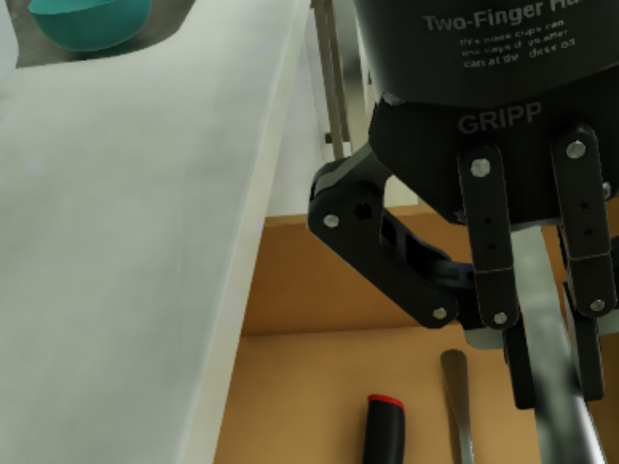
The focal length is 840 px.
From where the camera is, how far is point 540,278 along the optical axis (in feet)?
1.12

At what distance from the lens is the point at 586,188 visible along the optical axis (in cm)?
23.1

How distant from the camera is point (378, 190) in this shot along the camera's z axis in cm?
24.7

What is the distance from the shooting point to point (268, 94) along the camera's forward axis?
0.56 m

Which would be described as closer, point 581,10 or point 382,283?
point 581,10

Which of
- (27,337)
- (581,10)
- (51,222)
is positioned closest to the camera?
(581,10)

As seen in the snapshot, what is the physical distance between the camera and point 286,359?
58.8 cm

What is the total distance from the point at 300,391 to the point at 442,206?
0.34 metres

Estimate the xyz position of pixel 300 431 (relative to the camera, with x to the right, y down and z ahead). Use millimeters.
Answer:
(-6, 126, 529)

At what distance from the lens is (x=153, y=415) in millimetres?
316

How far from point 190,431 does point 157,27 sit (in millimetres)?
970

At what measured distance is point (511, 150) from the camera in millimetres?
233

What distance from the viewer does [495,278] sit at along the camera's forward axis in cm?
25.5

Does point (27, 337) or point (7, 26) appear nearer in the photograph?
point (27, 337)

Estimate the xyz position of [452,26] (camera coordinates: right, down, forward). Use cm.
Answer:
(3.3, -4.7, 19.2)

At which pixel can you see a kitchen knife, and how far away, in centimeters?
(386, 428), 49.9 centimeters

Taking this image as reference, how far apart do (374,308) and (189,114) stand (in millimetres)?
187

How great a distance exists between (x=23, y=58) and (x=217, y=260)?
88.4 centimetres

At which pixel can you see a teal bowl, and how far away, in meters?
(82, 16), 1.061 meters
